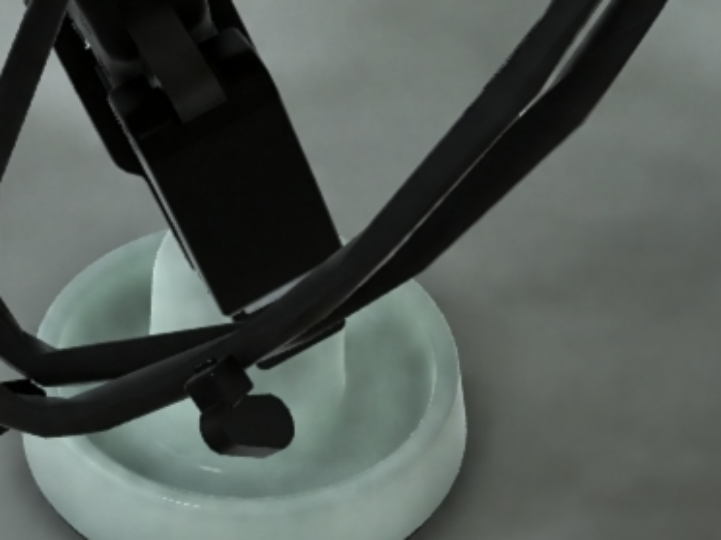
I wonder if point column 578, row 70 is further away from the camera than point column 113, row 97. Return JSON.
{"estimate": false}
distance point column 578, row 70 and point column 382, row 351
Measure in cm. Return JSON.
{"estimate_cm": 34.5}
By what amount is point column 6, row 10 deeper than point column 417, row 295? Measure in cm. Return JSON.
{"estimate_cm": 11.8}
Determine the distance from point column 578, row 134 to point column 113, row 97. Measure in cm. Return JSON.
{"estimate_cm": 25.8}
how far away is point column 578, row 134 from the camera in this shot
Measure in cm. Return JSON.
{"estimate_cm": 73.4}
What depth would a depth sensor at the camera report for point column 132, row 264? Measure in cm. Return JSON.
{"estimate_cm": 65.3}
